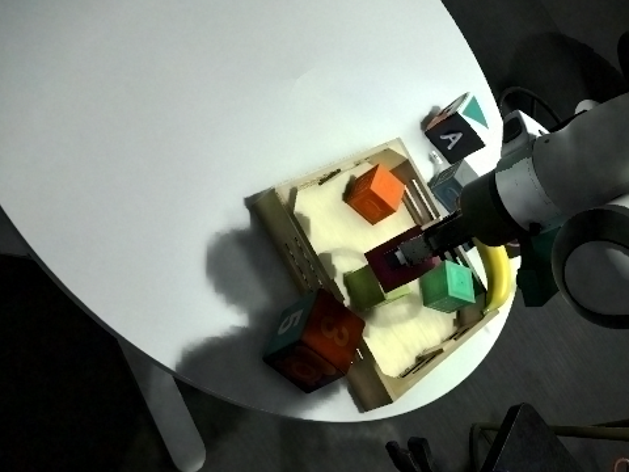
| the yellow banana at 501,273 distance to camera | 110.4 cm. |
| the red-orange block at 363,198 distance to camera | 106.8 cm. |
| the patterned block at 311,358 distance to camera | 86.1 cm. |
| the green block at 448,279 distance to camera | 107.8 cm. |
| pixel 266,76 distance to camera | 109.2 cm. |
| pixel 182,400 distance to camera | 163.3 cm. |
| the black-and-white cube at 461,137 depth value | 124.1 cm. |
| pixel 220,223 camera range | 94.1 cm. |
